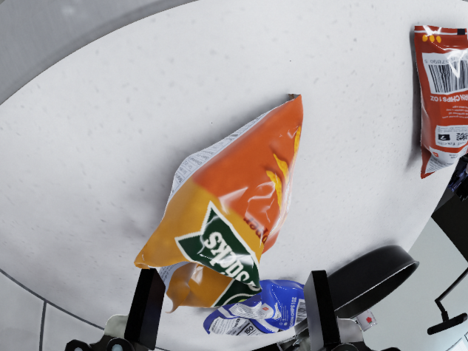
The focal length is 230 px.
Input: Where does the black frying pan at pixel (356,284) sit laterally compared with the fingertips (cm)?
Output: Roughly 17.0cm right for the black frying pan at pixel (356,284).
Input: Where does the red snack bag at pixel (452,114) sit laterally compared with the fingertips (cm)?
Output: Roughly 17.7cm right for the red snack bag at pixel (452,114).
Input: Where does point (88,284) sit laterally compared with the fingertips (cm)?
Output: Roughly 15.7cm left for point (88,284).
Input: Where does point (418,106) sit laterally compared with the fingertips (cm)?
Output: Roughly 16.4cm right for point (418,106).
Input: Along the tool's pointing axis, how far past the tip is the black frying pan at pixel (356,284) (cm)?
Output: It's 6.8cm.
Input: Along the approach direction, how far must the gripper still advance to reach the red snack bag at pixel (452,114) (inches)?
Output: Around 2.9in to go.
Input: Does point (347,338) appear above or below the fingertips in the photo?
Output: In the photo, point (347,338) is below the fingertips.
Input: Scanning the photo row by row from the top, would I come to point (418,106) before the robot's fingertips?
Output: Yes.
